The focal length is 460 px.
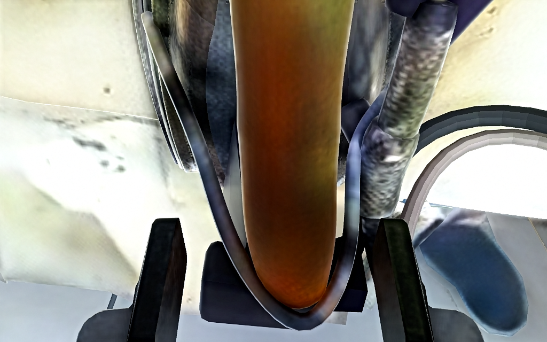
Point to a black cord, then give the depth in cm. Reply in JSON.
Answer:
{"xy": [439, 123], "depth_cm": 25.9}

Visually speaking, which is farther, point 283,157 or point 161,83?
point 161,83

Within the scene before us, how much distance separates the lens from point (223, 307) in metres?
0.207

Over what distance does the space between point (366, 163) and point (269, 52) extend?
0.090m

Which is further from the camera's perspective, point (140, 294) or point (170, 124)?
point (170, 124)

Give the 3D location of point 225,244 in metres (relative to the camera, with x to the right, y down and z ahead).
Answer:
(-0.019, 0.029, 0.182)

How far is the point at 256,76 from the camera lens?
121mm

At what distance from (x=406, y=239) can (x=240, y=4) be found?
7.4 cm

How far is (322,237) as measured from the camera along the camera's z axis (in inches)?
6.21

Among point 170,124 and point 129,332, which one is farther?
point 170,124

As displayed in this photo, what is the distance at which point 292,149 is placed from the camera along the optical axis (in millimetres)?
132

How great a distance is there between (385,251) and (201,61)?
117 millimetres

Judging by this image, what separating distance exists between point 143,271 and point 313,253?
6.3cm

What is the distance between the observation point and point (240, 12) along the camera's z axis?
4.51 inches

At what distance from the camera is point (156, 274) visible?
0.116 meters

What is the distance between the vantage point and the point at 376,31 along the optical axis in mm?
201

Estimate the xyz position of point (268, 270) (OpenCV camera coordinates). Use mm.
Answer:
(-2, 36, 166)

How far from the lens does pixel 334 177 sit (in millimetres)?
151
